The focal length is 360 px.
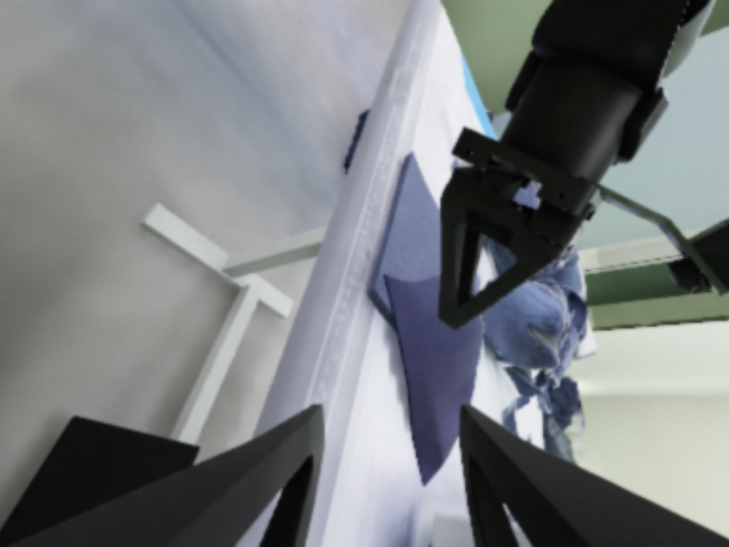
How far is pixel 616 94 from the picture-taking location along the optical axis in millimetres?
148

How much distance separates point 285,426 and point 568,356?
394mm

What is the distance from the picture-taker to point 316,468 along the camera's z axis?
101mm

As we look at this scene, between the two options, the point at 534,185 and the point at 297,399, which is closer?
the point at 297,399

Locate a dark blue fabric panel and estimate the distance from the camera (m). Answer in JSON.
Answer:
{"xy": [403, 240], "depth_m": 0.276}

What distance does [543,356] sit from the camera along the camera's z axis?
377 mm

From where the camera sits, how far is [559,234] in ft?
0.51

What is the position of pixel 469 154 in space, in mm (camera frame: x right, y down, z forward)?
(48, -54, 161)

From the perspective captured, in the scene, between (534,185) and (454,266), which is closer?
(454,266)

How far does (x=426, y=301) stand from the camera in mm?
284

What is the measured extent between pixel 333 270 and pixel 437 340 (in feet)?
0.36

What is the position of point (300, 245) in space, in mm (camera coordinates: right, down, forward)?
(-137, -61, 818)

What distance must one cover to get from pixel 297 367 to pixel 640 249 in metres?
1.53

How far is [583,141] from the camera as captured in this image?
6.14 inches

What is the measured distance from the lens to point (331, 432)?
0.646 ft

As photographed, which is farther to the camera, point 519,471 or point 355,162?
point 355,162

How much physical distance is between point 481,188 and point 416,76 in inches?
10.81

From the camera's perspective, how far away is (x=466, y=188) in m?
0.18
